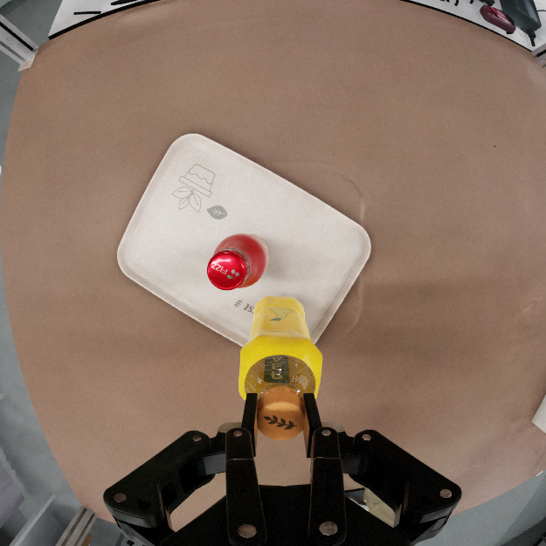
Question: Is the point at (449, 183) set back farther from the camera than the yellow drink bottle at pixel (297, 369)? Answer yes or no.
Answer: Yes.

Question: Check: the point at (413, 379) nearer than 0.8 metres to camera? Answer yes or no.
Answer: Yes.

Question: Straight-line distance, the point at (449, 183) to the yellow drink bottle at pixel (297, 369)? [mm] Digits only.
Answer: 364

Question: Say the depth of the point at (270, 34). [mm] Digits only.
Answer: 327

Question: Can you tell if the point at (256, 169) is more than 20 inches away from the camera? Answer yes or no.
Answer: No.

